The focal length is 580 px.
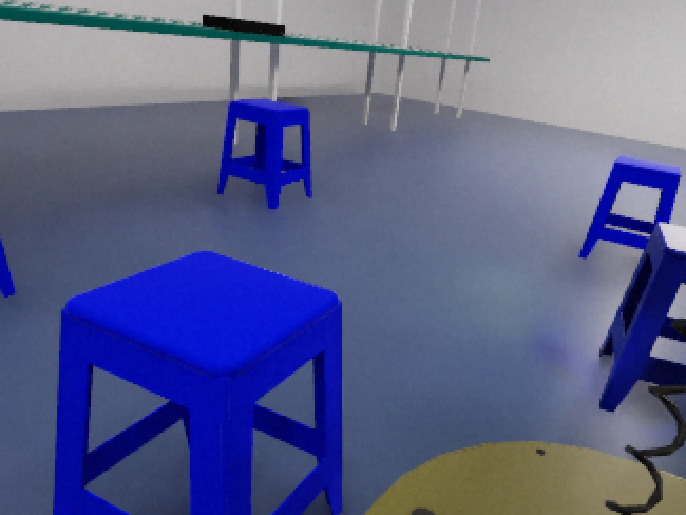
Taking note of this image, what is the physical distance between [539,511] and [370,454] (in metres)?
0.622

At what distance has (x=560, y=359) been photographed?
5.516 ft

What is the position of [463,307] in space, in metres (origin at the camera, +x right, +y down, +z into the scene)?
(0.434, 0.176, 1.969)

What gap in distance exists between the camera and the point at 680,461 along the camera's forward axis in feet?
4.188

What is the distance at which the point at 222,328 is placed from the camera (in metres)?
0.752

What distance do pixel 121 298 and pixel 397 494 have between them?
448 mm

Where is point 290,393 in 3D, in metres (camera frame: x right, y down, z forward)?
(-0.115, 0.334, 1.400)

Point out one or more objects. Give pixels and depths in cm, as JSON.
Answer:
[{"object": "blue plastic stool", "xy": [226, 307], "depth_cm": 80.9}]

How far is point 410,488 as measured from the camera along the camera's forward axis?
0.648m

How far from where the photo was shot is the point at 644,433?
1.366 m

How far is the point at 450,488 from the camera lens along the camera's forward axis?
652mm

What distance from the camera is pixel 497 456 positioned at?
71.2 cm

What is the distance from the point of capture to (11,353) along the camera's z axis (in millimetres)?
1459
